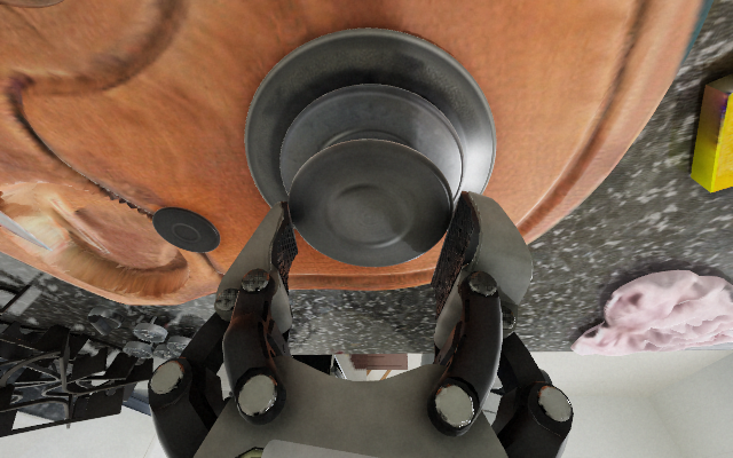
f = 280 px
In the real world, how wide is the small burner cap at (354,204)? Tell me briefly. Around 7 centimeters, I'd say.
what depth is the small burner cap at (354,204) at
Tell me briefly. Somewhere near 13 centimeters.
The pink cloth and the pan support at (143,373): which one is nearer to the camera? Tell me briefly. Closer: the pink cloth
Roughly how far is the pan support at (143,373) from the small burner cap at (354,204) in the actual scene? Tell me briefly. roughly 61 centimeters
